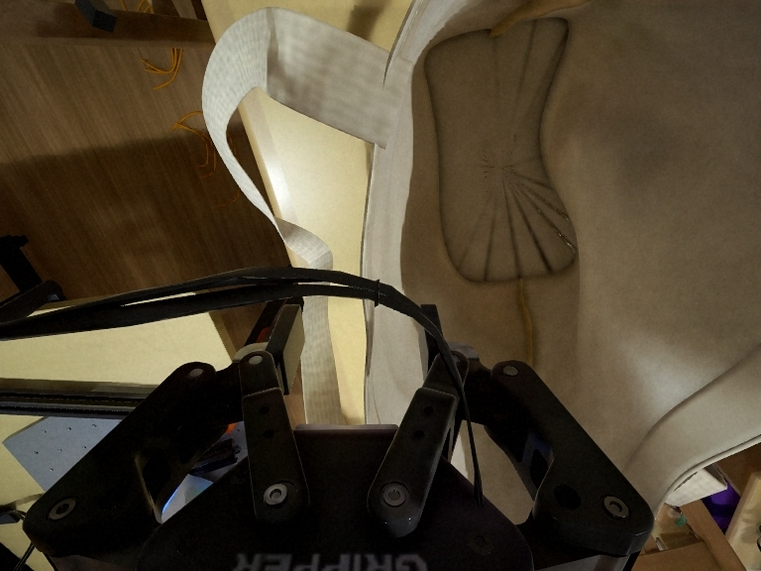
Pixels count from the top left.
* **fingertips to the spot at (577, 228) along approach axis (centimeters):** 14
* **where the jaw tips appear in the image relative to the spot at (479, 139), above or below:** below
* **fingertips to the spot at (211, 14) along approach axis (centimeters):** 30
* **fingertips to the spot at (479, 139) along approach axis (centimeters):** 29
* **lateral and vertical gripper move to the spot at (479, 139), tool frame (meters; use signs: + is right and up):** [+0.12, +0.05]
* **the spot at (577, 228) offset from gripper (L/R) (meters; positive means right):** +0.17
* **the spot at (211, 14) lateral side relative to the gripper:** left
